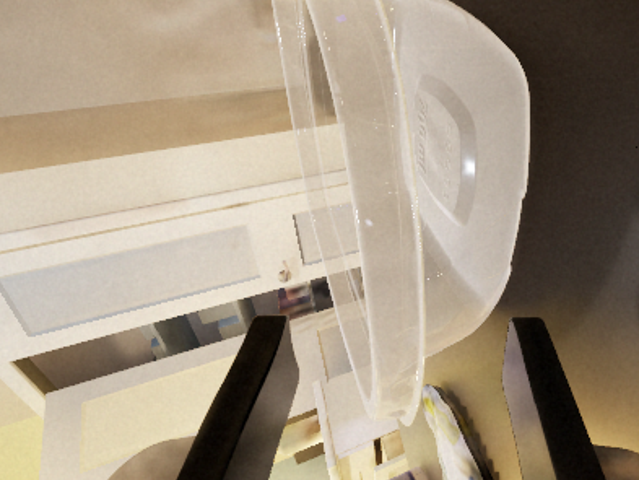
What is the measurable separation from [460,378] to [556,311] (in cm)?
12.4

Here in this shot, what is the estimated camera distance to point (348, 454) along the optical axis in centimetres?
185.8

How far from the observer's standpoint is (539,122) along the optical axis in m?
0.091

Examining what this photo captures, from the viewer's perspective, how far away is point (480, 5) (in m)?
0.103

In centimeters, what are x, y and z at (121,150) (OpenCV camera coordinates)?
(-65.7, -35.2, 156.6)

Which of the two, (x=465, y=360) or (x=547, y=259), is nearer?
(x=547, y=259)

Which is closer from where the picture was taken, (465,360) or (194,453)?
(194,453)

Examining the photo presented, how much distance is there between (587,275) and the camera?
0.089 meters

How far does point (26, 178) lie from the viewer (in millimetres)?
1543

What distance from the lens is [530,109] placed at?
0.093 metres

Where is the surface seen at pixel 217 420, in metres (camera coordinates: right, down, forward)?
(-0.014, 0.028, 0.074)

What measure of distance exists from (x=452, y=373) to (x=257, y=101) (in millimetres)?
1801

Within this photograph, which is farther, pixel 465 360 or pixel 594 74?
pixel 465 360

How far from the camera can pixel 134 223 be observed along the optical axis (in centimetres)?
169.5

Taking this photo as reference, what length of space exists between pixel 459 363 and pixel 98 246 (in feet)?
5.795

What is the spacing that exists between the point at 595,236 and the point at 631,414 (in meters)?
0.047

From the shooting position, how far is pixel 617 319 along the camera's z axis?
0.083 meters
